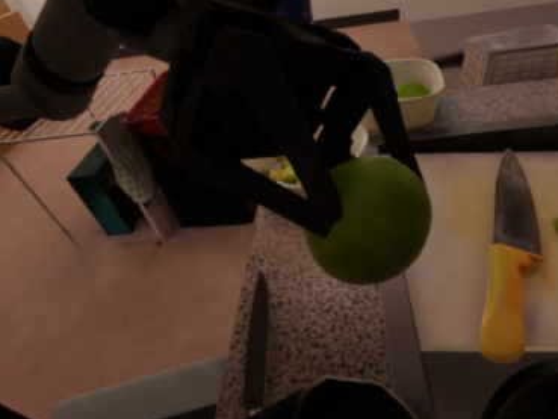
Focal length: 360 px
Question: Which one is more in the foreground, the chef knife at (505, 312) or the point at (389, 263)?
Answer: Closer: the point at (389, 263)

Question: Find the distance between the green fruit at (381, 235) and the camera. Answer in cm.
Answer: Its depth is about 12.4cm.

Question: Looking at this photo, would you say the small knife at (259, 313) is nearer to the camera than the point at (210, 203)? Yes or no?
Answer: yes

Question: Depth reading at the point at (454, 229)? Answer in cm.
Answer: The depth is 35.6cm.

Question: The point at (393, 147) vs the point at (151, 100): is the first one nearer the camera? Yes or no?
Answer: yes

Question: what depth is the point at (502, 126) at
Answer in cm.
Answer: 44.5cm or so.

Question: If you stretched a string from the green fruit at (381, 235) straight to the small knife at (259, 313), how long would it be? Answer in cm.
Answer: 20.3cm or so.

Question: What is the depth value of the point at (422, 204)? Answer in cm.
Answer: I'd estimate 13.1cm.

